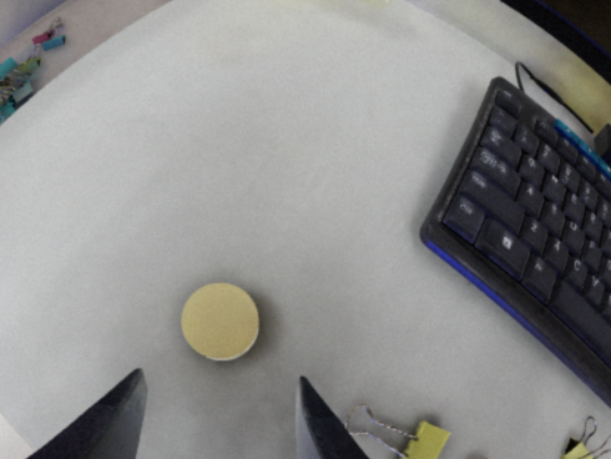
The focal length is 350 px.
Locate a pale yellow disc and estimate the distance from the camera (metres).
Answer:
(225, 336), 0.132 metres

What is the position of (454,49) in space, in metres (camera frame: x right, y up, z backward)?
(0.135, 0.156, -0.261)

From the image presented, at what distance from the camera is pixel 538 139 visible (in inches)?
7.14

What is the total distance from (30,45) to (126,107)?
0.267 m

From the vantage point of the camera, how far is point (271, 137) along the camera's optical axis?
0.191 m

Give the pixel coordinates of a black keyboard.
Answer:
(582,255)

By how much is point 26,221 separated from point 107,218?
0.054m

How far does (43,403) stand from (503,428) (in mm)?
228

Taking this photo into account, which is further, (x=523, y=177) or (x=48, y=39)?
(x=48, y=39)

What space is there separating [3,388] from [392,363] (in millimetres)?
192

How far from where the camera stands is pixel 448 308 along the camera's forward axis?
163mm

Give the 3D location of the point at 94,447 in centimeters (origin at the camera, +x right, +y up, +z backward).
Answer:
(-4.6, -4.9, -5.7)

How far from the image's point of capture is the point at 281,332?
14.8cm

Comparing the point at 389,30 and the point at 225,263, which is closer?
the point at 225,263

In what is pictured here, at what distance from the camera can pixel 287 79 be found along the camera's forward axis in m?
0.213

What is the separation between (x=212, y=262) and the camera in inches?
6.18

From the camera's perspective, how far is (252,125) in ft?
0.634

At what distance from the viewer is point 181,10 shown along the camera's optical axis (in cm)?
24.0

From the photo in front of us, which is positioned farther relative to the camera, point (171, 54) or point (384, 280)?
point (171, 54)
